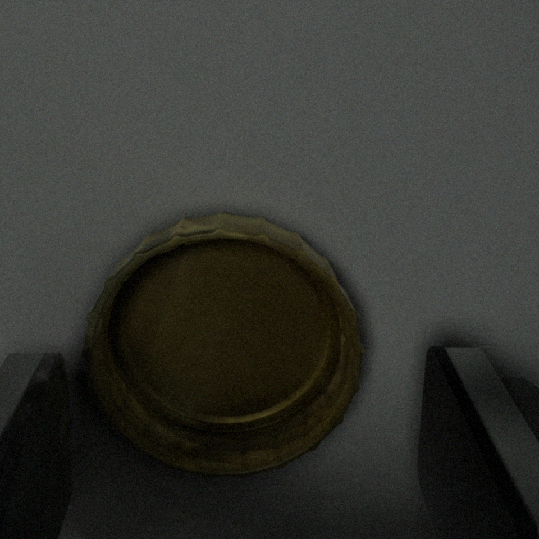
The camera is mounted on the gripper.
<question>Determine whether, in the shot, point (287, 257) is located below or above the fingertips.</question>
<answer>Above</answer>
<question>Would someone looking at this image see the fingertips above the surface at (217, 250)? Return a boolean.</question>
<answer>False</answer>
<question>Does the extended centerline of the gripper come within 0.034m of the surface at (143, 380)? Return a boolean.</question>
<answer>True</answer>
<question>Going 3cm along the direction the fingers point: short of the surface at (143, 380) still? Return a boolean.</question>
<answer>False</answer>
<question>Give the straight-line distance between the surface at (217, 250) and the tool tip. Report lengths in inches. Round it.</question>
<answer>1</answer>
